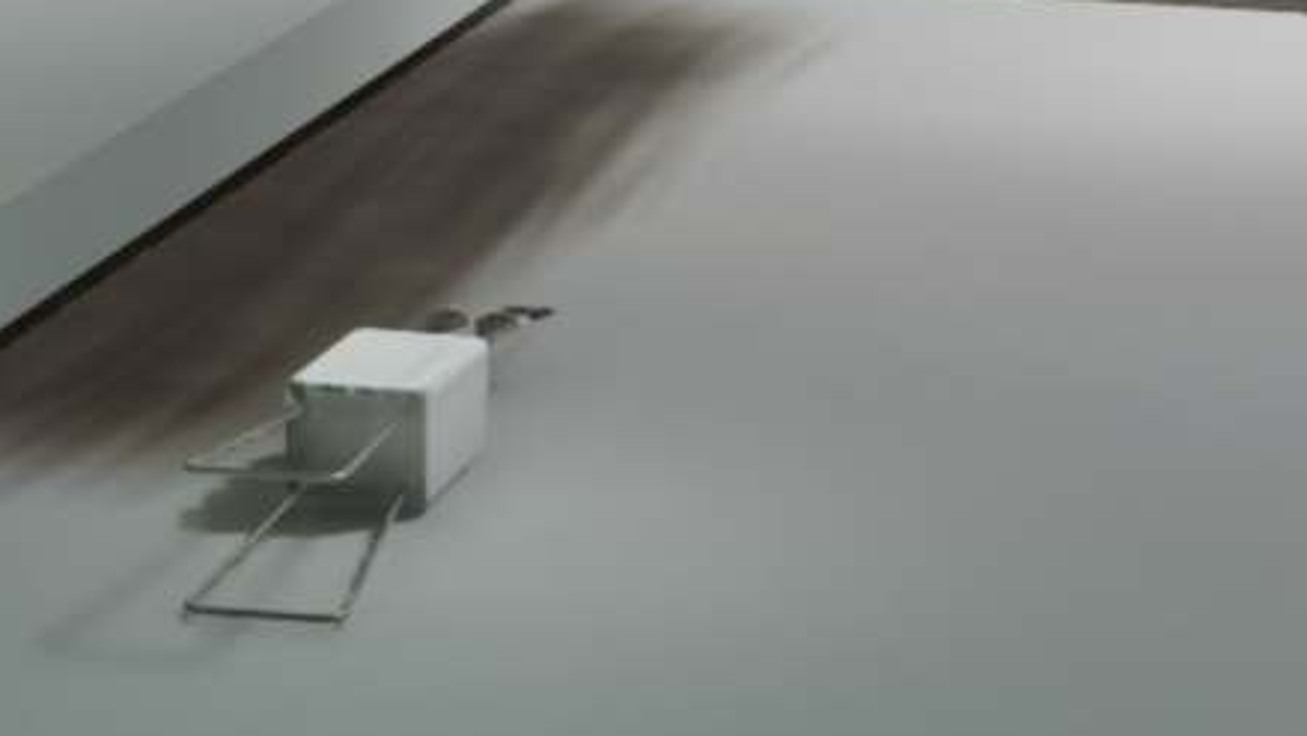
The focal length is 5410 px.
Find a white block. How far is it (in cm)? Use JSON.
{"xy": [436, 409], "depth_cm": 69.4}
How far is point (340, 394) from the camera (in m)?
0.692
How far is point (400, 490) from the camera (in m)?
0.692
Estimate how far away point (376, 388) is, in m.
0.691
